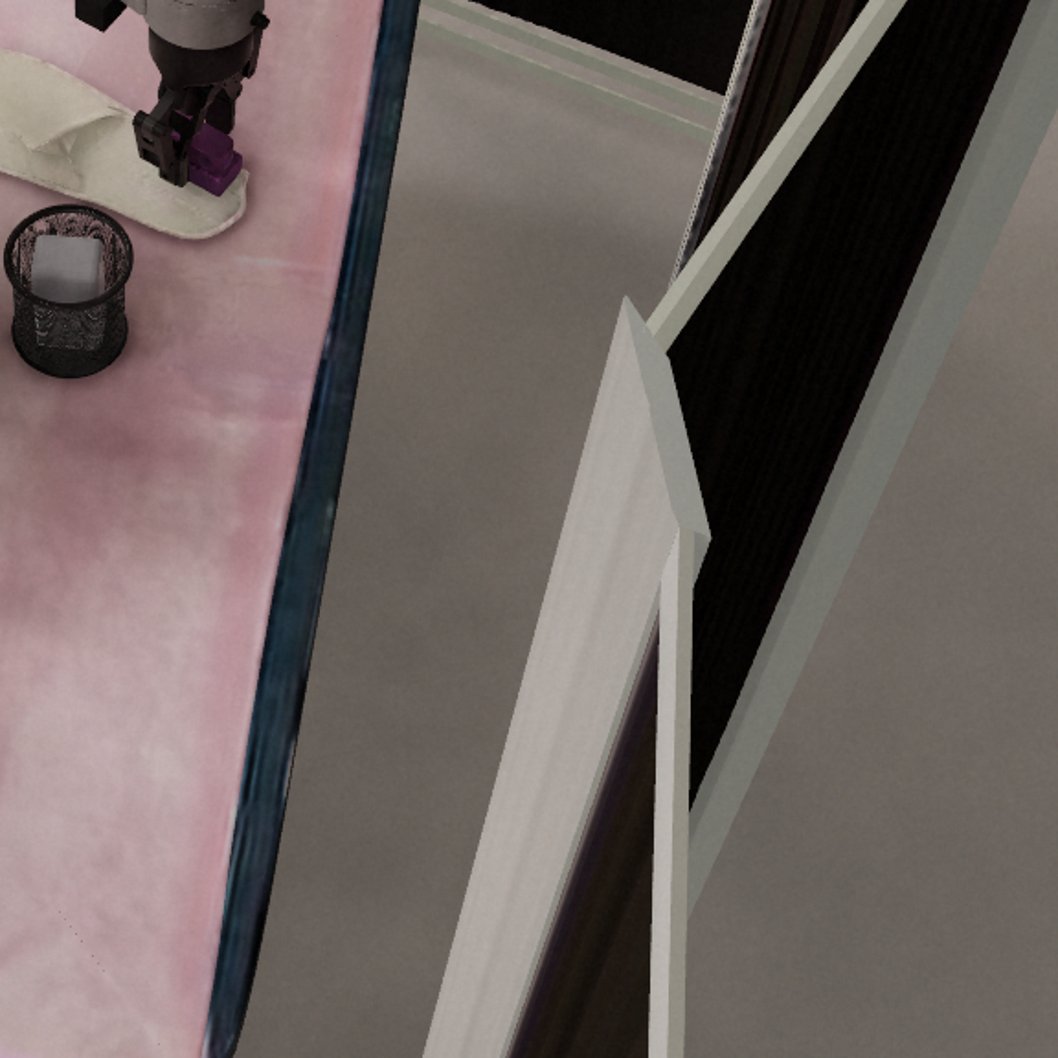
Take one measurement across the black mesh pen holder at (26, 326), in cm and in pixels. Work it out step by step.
Actual span ≈ 12.6 cm
Edges: (68, 204), (68, 377)
Span in pixels = 377 - 204 = 173 px
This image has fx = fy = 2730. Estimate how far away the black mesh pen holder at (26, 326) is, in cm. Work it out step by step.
Distance = focal length * actual span / span in pixels = 2730 * 12.6 / 173 = 198.8 cm
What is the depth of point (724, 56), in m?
2.861
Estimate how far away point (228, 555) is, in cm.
190.3
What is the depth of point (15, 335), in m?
1.989
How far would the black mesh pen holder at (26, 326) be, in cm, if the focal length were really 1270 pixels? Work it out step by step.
Distance = focal length * actual span / span in pixels = 1270 * 12.6 / 173 = 92.5 cm
